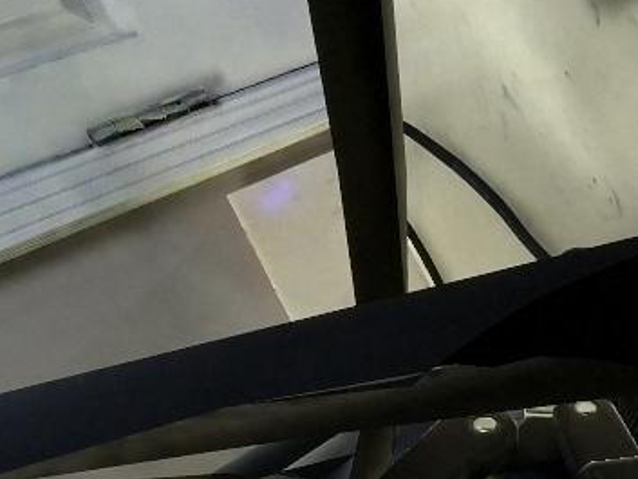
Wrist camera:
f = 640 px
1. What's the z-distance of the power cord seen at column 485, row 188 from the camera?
312 mm
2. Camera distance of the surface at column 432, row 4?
280 mm
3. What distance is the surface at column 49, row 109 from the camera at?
630 mm
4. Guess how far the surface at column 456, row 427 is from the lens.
113 mm
